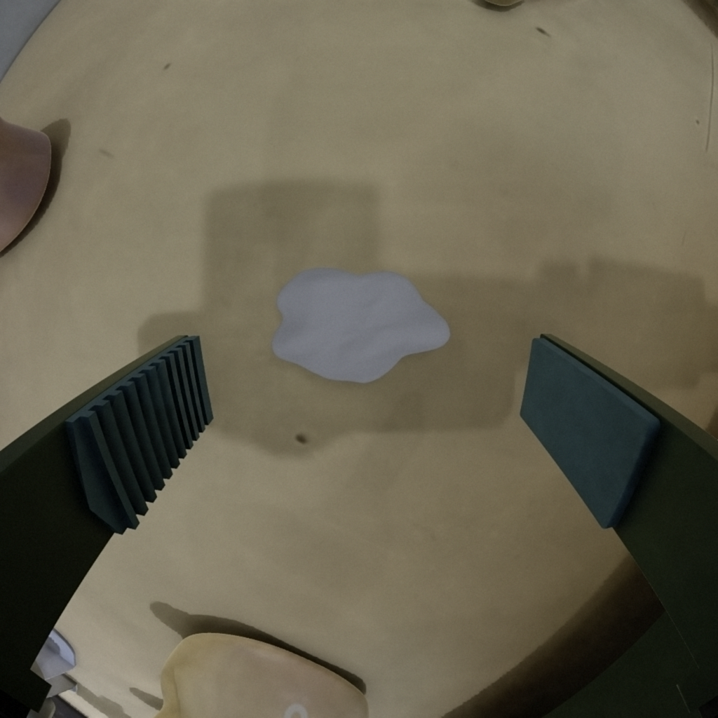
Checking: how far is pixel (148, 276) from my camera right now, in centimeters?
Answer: 13.8cm
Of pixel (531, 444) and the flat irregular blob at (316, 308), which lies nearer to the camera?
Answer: the flat irregular blob at (316, 308)
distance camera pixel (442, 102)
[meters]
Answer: 0.127m
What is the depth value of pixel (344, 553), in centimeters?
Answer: 15.6cm
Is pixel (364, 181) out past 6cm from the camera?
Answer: yes
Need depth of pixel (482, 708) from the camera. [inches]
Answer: 7.3in
